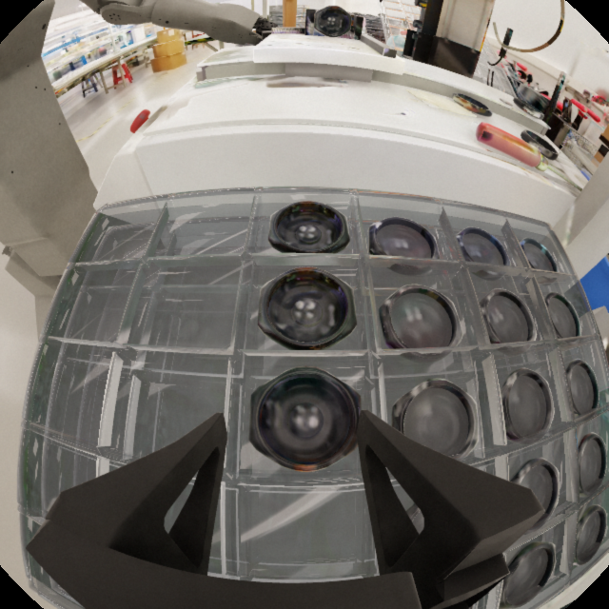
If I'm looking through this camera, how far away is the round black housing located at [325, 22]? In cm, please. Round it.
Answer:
23 cm
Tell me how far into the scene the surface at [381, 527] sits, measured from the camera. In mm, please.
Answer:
69 mm
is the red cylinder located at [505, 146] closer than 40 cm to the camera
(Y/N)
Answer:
Y
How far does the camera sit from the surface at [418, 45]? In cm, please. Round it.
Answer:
36 cm
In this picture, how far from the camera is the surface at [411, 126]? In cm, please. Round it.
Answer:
17 cm
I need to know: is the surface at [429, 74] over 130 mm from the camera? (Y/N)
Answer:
Y
